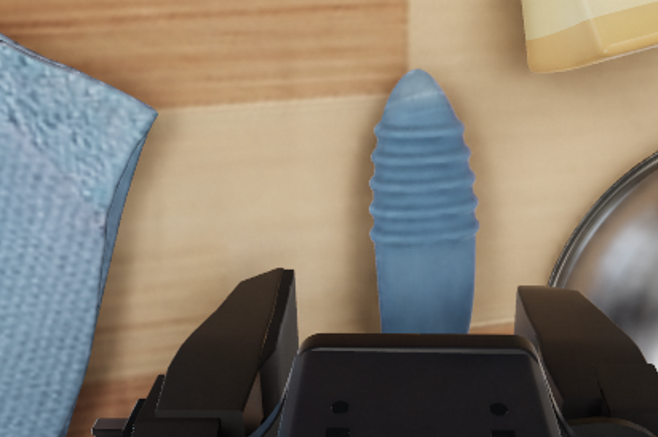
the point at (609, 297) lateral position vs fingertips ... right: 4.5 cm
Image up/down needed from the gripper axis for the spoon ... up
the spoon depth ... 15.8 cm
